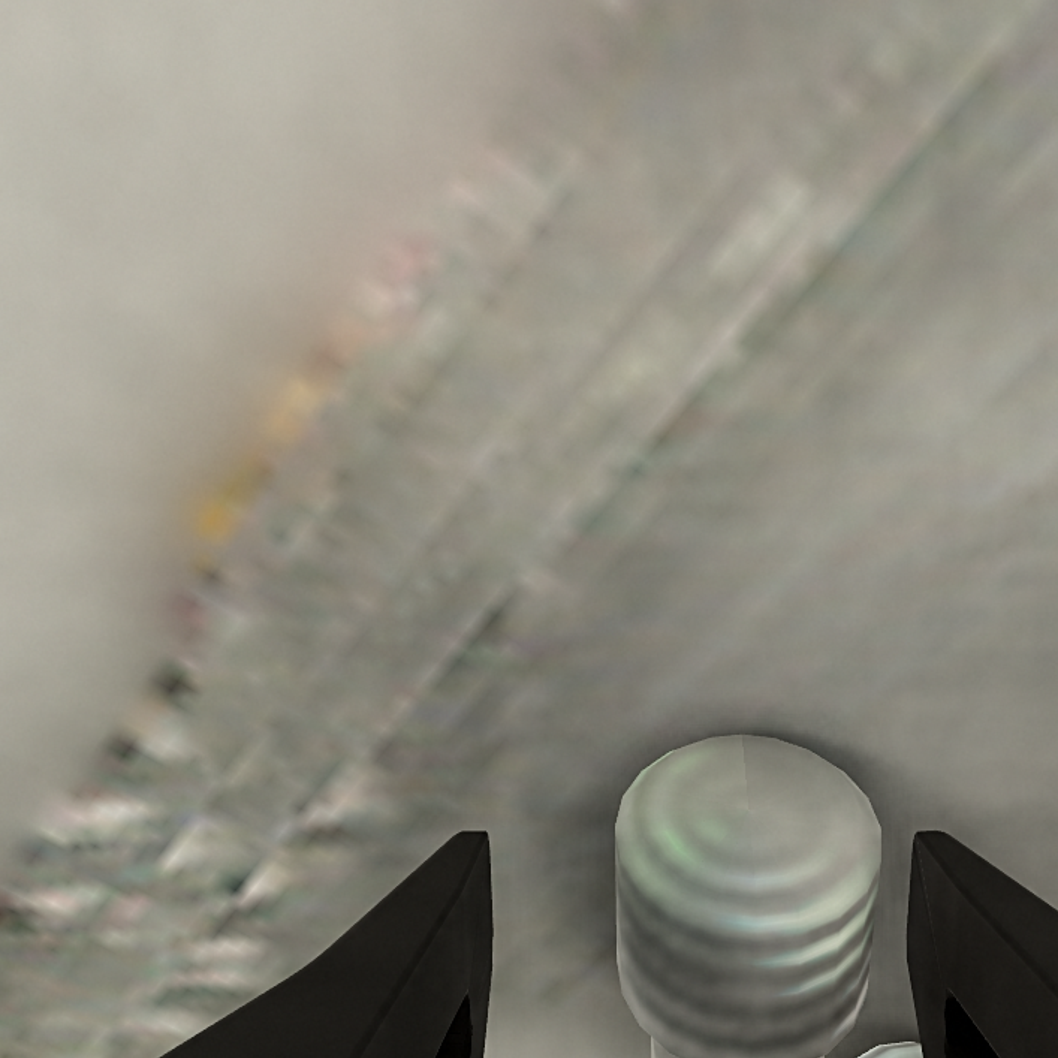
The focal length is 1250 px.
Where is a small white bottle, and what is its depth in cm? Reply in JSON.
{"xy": [751, 959], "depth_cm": 10.4}
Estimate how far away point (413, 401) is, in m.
0.109
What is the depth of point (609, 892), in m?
0.133
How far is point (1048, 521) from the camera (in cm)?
11.3
